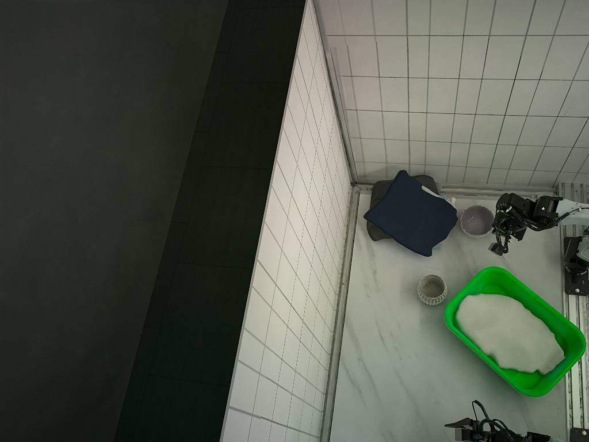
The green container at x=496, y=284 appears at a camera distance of 1.82 metres.
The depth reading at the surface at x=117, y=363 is 2.64 metres.
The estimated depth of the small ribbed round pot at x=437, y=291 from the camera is 1.86 metres.
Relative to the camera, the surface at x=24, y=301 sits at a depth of 2.02 metres.
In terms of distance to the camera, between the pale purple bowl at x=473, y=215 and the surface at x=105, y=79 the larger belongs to the surface at x=105, y=79.
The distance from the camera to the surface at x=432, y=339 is 1.80 metres.
